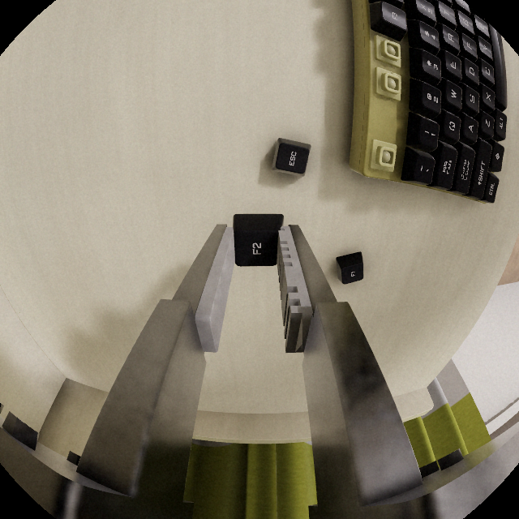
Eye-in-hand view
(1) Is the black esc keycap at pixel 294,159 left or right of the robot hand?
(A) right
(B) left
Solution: (A)
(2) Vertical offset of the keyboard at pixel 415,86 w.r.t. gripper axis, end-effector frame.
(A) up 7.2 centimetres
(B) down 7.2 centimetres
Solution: (A)
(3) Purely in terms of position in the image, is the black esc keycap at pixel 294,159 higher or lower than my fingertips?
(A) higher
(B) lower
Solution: (A)
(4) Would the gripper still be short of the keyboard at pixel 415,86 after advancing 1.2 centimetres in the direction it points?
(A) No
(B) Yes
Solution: (B)
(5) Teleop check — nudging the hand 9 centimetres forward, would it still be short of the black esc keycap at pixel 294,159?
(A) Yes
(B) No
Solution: (B)
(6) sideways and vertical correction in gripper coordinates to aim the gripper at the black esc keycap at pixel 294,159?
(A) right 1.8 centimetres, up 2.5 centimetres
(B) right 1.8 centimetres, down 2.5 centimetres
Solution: (A)
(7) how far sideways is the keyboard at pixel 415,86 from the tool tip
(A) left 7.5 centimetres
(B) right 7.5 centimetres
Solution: (B)
